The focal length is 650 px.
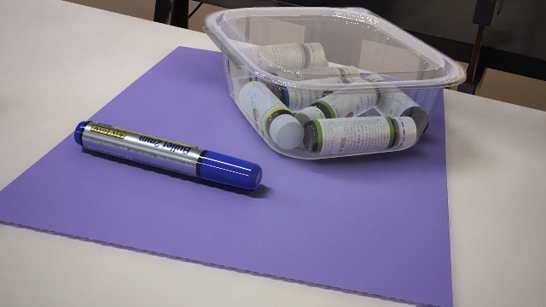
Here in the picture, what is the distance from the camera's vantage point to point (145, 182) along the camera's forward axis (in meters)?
0.405

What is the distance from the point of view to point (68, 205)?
1.231ft

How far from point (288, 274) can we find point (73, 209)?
131 millimetres

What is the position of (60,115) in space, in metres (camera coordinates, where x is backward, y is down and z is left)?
(-0.487, -0.028, 0.159)

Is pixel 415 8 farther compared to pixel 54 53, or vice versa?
pixel 415 8

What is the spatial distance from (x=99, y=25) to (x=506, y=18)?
0.474 m

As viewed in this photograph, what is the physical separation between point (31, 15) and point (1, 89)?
216 millimetres

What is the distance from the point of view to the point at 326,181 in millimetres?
424

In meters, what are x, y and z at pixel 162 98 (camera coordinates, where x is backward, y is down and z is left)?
(-0.526, -0.044, 0.089)

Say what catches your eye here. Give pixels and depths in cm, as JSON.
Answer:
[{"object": "clear plastic container", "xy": [310, 49], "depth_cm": 45.1}, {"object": "marker", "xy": [133, 141], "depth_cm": 41.5}]

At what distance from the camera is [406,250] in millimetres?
360

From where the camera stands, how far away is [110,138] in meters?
0.419

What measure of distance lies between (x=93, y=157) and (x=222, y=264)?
141 mm

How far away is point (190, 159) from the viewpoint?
403 mm

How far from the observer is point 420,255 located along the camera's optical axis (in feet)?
1.171

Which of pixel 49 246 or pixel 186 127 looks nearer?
pixel 49 246

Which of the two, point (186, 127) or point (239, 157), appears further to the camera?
point (186, 127)

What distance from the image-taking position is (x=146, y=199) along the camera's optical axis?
1.271ft
